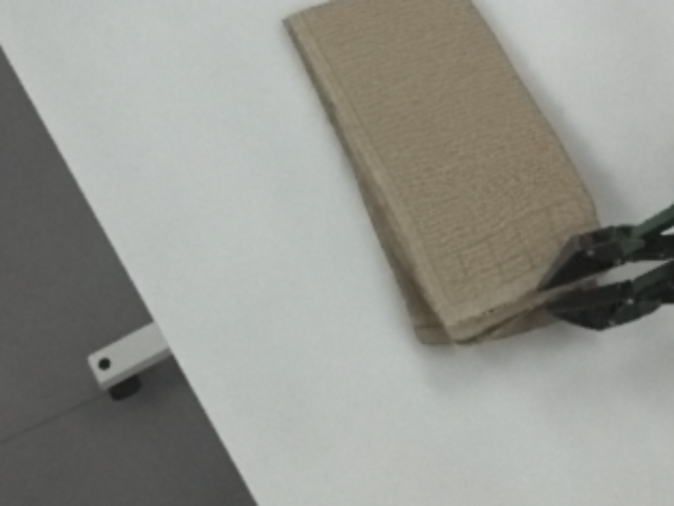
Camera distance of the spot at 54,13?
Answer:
2.14 metres
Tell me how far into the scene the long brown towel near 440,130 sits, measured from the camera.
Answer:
2.02 metres
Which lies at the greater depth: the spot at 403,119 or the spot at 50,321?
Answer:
the spot at 50,321
